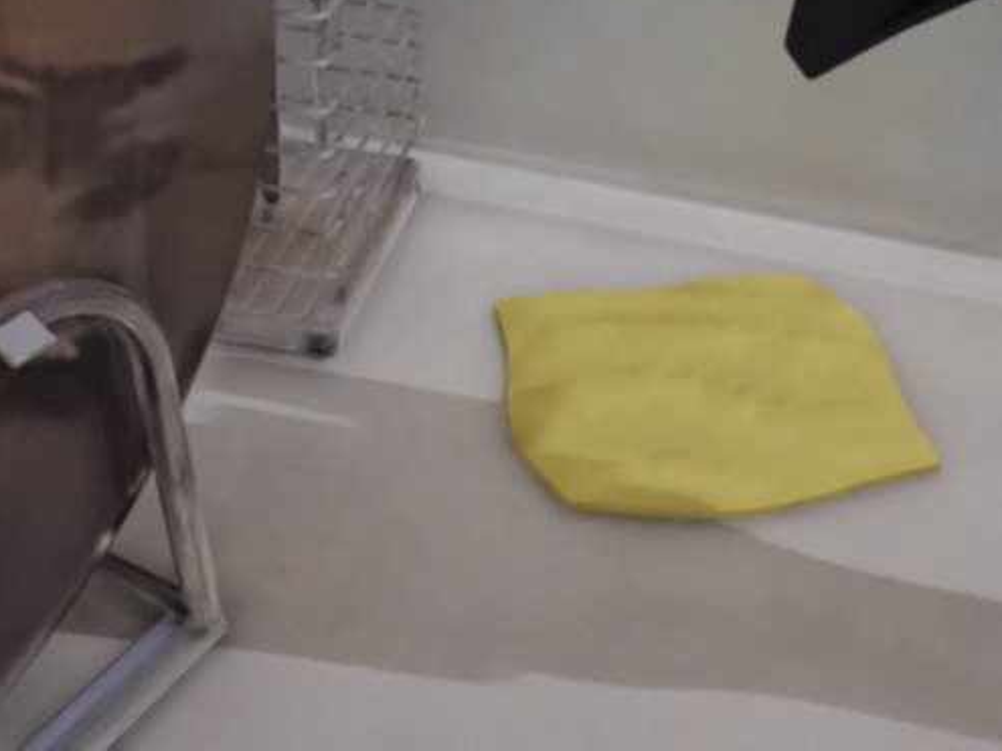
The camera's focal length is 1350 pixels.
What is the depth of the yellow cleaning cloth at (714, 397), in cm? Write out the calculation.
Real size ~ 16.4 cm
Endpoints: (508, 417), (896, 381)
Apparent size = sqrt((896 - 508)**2 + (417 - 381)**2) = 390 px
Depth = focal length * real size / apparent size = 1350 * 16.4 / 390 = 56.8 cm
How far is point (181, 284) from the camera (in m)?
0.399
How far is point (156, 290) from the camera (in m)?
0.390
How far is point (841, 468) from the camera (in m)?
0.526
